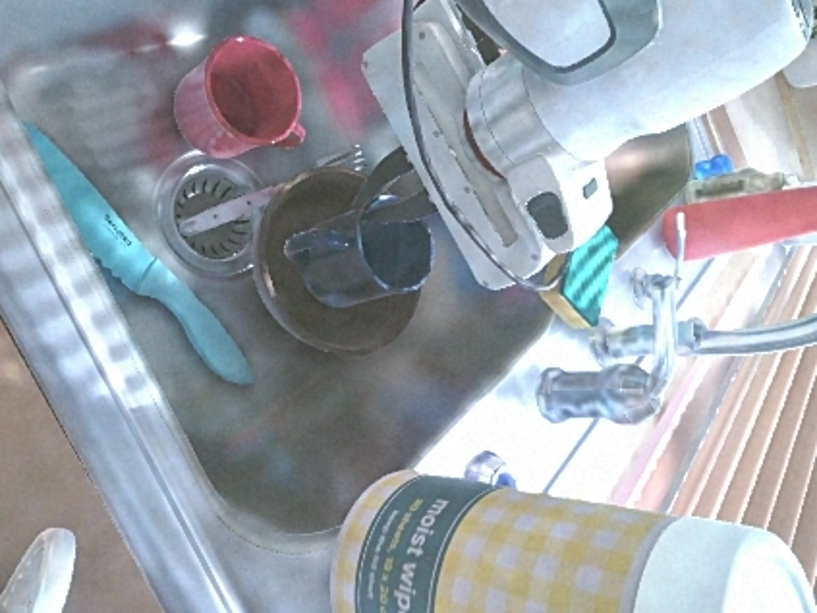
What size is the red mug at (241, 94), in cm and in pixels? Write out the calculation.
Physical size: about 11.0 cm
Endpoints: (173, 106), (299, 85)
Size in the image = sqrt((299 - 173)^2 + (106 - 85)^2) = 128 px
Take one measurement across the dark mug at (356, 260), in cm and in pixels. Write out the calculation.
Physical size: about 12.3 cm
Endpoints: (305, 284), (428, 229)
Size in the image = sqrt((428 - 305)^2 + (284 - 229)^2) = 135 px
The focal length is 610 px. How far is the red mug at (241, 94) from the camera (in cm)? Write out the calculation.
Distance = focal length * physical size / size in the image = 610 * 11.0 / 128 = 52.4 cm
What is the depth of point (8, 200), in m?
0.270
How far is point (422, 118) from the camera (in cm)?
43.1
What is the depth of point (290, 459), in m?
0.457
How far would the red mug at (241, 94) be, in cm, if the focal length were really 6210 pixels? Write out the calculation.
Distance = focal length * physical size / size in the image = 6210 * 11.0 / 128 = 533.7 cm
